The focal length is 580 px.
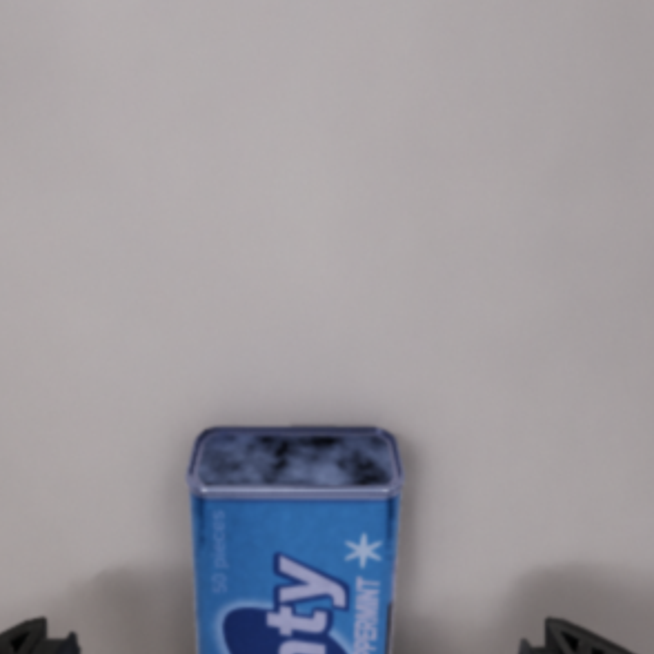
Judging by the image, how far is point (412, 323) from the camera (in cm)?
11.6

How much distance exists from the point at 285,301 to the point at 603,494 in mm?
81

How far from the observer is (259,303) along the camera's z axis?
0.112 meters

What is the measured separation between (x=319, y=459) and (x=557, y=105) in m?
0.078

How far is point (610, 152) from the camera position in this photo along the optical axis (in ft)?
0.329

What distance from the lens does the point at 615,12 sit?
88 mm

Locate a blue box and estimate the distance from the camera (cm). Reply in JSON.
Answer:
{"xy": [312, 610], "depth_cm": 12.5}

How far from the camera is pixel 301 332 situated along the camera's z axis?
116 millimetres

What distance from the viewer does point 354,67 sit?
0.299ft

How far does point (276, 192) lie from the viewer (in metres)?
0.102

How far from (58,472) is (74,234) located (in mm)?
53

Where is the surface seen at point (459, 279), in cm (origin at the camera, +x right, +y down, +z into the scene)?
(2.5, -1.1, 11.1)

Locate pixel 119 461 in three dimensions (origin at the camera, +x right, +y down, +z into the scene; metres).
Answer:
(-0.043, 0.025, 0.129)

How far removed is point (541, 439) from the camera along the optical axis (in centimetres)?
13.0
